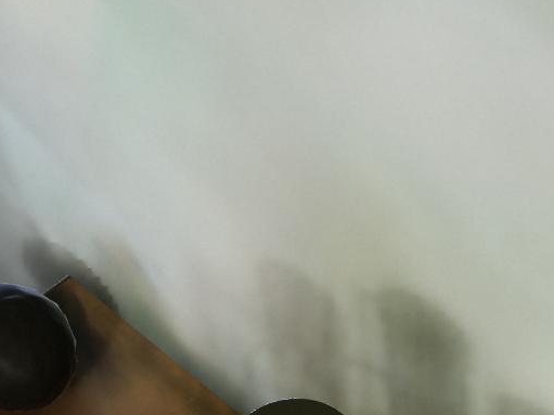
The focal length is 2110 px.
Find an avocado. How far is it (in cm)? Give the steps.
Location: (25, 345)
Opposite edges: (9, 283), (9, 411)
Size in pixels = 411 − 283 = 128 px
Physical size ≈ 6.0 cm
Depth = focal length × physical size / size in pixels = 2110 × 6.0 / 128 = 98.9 cm
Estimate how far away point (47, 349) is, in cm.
96.6
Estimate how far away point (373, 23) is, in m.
0.69
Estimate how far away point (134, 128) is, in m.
0.89
